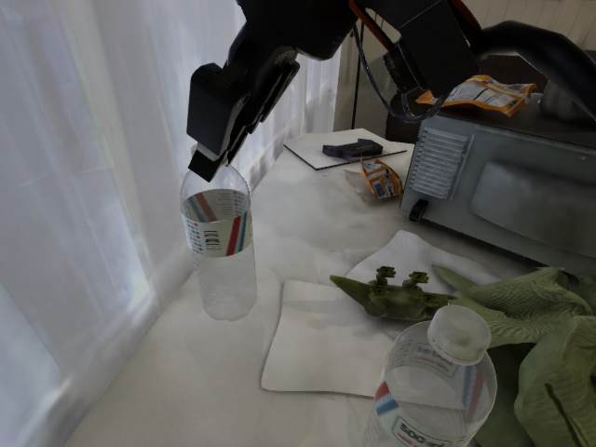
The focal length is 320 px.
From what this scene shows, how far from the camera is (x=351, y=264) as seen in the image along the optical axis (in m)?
0.500

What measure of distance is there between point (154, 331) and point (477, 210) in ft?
1.603

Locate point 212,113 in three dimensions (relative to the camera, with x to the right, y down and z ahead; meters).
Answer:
(-0.049, -0.064, 0.186)

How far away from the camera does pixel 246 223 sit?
29.8 centimetres

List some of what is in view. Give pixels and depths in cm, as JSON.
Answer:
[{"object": "green dinosaur", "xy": [375, 304], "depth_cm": 39.0}, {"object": "white board", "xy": [308, 155], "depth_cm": 82.3}, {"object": "water bottle", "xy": [221, 249], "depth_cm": 29.3}, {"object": "white sheet", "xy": [330, 354], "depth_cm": 36.8}]

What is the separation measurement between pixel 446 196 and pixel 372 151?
335mm

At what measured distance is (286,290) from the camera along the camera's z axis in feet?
1.457

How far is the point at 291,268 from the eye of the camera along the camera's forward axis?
1.596 ft

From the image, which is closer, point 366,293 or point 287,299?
point 366,293

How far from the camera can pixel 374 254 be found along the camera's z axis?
50.5cm

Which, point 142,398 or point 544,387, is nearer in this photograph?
point 544,387

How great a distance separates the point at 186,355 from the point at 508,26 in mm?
390

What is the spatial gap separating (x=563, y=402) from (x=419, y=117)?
0.263 m

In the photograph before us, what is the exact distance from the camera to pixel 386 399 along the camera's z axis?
20.7cm

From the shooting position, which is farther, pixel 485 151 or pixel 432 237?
pixel 432 237

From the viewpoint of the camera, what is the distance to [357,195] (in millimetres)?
679

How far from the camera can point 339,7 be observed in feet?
0.566

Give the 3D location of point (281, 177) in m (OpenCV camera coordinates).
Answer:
(-0.037, -0.105, 0.731)
